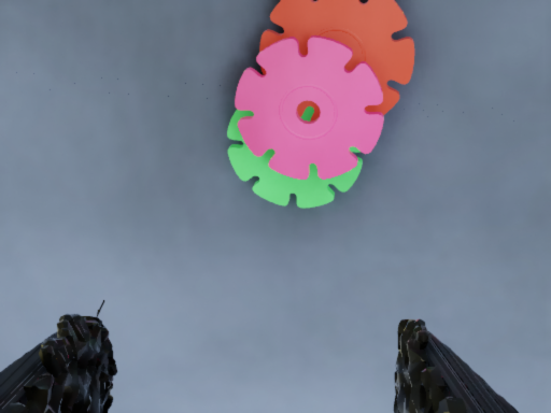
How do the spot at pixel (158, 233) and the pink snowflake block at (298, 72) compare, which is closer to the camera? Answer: The pink snowflake block at (298, 72).
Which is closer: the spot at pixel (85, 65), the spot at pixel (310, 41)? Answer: The spot at pixel (310, 41).
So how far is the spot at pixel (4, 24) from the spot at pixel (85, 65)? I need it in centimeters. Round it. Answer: About 2 centimeters.
